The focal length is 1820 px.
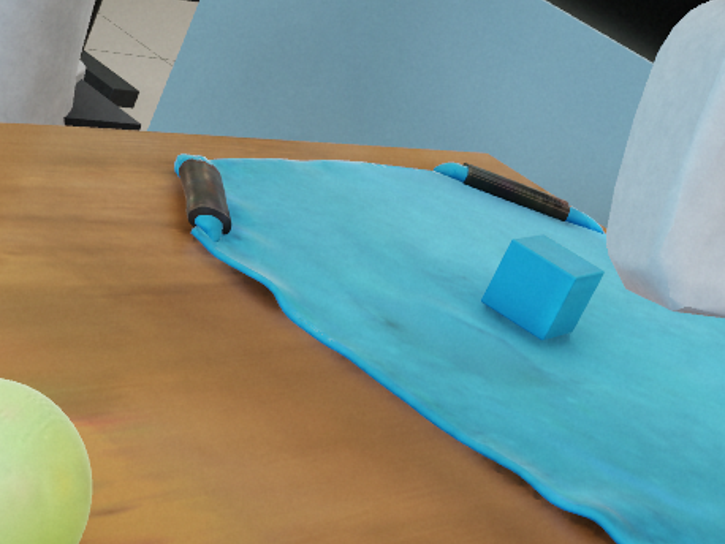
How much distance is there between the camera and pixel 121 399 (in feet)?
1.595

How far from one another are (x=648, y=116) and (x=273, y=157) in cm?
33.1

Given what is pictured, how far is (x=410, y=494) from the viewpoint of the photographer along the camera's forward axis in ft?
1.674

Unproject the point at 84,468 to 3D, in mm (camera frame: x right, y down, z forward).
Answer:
(-56, 40, 363)

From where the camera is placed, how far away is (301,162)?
75.3 cm

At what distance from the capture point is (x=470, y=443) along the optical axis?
557 mm

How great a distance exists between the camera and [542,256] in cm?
66.7

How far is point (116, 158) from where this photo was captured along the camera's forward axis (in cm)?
66.4

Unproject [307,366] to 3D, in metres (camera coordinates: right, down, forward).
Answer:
(-0.017, 0.029, 0.563)

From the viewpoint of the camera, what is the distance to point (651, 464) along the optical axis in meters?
0.607

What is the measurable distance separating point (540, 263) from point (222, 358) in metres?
0.168

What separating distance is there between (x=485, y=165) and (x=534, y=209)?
5.7cm

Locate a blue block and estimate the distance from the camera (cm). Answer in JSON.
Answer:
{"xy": [531, 279], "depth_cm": 67.0}

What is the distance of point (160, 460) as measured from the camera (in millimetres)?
463
